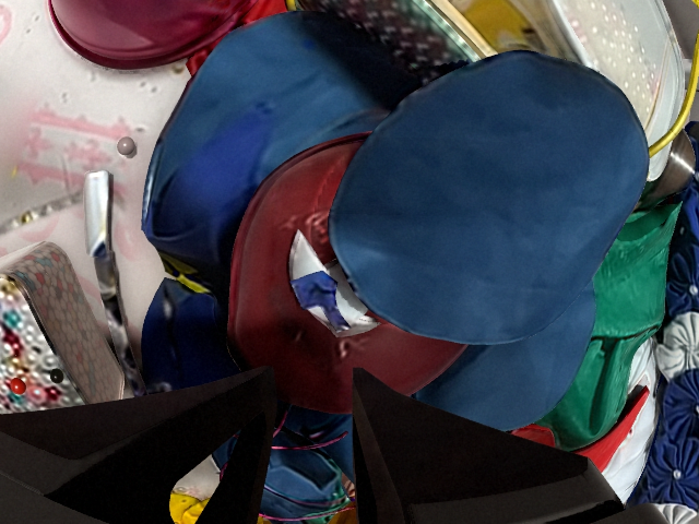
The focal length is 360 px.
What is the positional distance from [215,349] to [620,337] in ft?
0.706

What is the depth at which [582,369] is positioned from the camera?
6.24 inches

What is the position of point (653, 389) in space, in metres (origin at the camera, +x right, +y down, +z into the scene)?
(0.222, 0.093, 0.184)

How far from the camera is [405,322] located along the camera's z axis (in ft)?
0.427

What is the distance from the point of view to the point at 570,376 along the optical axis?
150mm

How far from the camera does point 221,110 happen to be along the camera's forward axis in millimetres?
117

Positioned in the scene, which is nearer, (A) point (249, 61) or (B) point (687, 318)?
(A) point (249, 61)

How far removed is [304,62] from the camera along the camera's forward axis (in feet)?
0.415

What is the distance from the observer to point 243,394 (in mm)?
67

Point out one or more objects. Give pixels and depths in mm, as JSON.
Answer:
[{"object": "scrap", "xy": [355, 308], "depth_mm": 157}, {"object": "blue circle", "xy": [458, 262], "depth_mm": 118}]

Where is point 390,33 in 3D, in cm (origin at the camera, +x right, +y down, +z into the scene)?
(1.4, -8.1, 10.9)

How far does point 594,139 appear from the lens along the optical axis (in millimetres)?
93

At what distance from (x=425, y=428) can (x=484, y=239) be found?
0.087 meters

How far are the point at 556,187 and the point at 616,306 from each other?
11.1 centimetres

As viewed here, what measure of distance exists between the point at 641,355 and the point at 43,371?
1.088 feet

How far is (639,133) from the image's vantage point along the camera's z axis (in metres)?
0.093

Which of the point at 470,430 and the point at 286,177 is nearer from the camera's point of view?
the point at 470,430
